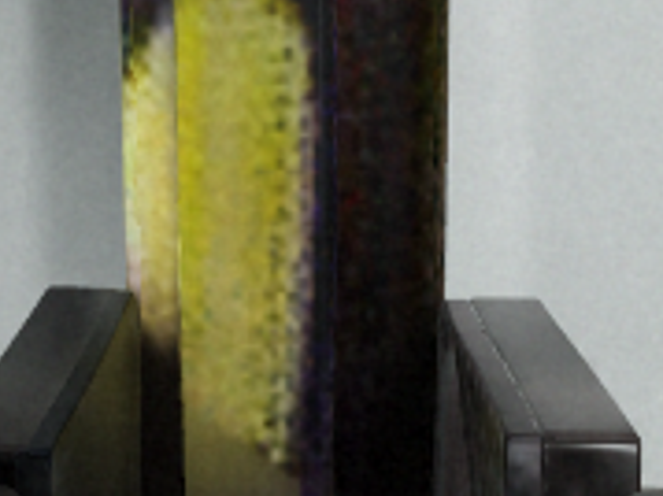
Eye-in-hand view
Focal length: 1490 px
Does pixel (498, 486) lie beyond 6 cm of the camera? True or false?
true
Next, the distance between pixel (431, 423) and pixel (498, 486).
3.4 cm
Looking at this photo, would you say pixel (587, 390) is nearer to the camera than pixel (461, 109)? True or false?
true
Pixel (205, 342) is how far from the camera?
11.2 cm
How far away does pixel (605, 16) sit from the point where this was shot?
16.1 cm
